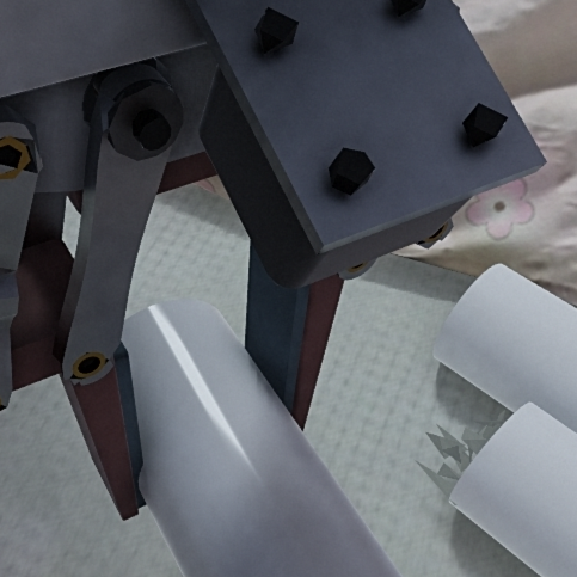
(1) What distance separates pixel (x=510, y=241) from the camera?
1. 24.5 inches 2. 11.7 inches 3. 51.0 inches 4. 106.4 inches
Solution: 2
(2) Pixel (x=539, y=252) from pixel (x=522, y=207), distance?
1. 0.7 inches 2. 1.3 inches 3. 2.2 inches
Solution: 1
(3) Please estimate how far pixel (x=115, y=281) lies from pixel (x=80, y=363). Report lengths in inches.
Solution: 0.8 inches
